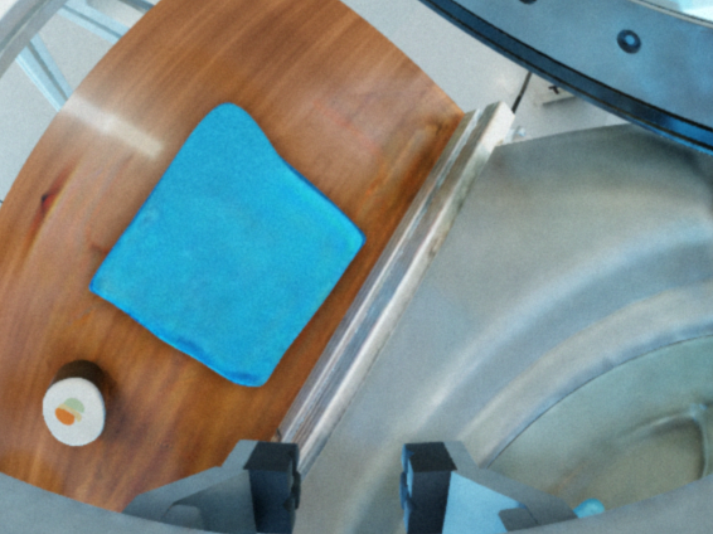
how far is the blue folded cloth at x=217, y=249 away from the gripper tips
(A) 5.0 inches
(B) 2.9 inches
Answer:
(A)
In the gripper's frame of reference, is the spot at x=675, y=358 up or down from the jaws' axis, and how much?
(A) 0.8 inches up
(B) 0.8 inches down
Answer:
(A)
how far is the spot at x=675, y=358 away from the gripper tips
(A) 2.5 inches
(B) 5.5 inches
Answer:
(B)
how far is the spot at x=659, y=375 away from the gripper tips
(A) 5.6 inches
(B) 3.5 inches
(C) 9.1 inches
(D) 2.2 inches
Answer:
(A)
